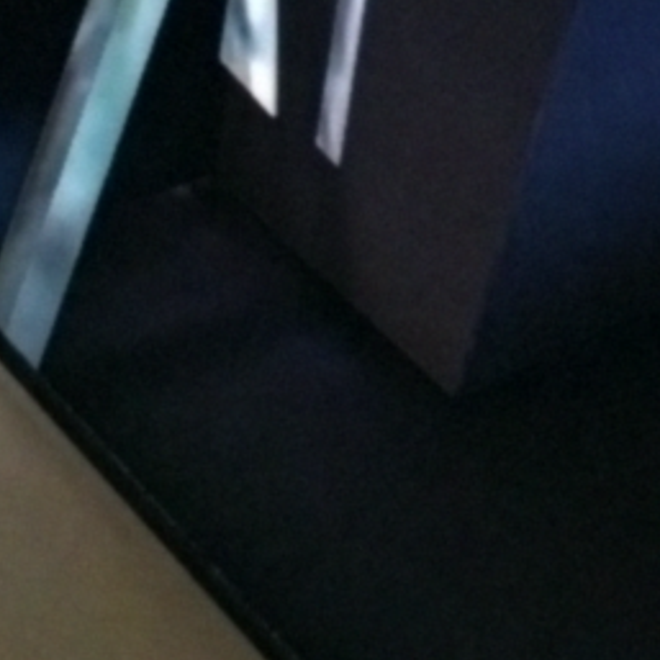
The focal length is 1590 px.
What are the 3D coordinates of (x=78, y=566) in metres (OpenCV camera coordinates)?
(-0.021, 0.019, 0.129)

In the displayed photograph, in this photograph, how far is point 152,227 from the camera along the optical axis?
0.208 meters

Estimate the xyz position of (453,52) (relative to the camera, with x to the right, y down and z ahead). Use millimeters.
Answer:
(13, -29, 173)

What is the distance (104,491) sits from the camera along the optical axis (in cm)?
13.6

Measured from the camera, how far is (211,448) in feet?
0.592

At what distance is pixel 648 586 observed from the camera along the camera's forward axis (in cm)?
17.5

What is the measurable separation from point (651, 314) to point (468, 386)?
3.4cm

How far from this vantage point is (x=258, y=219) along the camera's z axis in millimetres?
213

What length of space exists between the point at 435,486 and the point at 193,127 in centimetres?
6.1

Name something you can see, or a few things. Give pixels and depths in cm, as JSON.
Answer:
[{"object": "grey stick", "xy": [91, 147], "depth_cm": 17.3}]

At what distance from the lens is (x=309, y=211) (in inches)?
7.99

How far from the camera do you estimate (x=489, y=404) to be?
193 millimetres

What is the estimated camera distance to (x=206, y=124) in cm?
21.3
